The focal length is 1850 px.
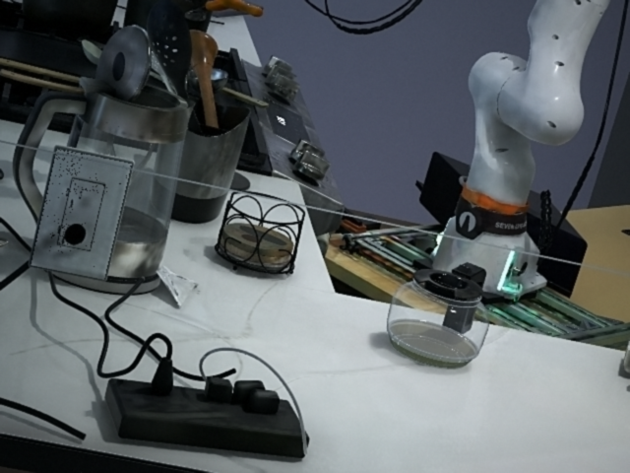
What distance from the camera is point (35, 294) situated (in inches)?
87.44

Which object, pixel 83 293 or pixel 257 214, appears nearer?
pixel 83 293

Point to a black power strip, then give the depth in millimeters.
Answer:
(251, 410), 1981 millimeters

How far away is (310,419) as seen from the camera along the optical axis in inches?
81.52

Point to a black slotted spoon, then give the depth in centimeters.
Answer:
(173, 68), 247.7 centimeters

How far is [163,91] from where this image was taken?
2331 mm

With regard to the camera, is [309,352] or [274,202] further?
[274,202]

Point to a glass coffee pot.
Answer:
(455,331)

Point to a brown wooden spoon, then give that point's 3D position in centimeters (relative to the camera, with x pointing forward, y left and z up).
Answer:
(205, 47), at (277.3, 16.5, 28.3)

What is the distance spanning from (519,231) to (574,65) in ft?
1.009

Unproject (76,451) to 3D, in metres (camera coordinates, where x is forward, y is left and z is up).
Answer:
(1.844, 0.238, -0.215)

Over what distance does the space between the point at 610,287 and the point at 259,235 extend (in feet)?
3.992

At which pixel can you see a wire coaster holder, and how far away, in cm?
(228, 207), 253.3 cm

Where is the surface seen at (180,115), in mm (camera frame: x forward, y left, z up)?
(2265, 165, 148)

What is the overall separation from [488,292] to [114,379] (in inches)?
52.43

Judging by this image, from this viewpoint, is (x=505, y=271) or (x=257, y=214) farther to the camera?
(x=505, y=271)

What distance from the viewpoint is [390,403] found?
217.5cm

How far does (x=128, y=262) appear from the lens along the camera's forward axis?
2.281 m

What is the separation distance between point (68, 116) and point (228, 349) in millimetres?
1037

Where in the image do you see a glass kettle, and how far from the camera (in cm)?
(145, 124), 223.3 cm

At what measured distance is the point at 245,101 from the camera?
3274mm

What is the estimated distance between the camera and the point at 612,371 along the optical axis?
2.483 meters

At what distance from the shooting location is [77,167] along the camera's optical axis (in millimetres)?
1759
